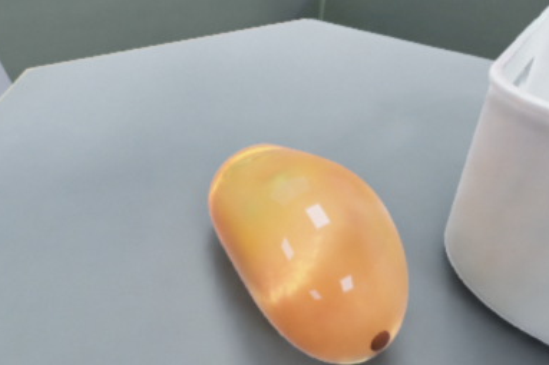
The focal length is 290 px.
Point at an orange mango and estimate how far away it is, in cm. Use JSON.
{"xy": [356, 271], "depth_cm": 8.4}
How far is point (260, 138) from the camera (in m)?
0.250
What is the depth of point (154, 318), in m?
0.130
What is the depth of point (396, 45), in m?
0.430
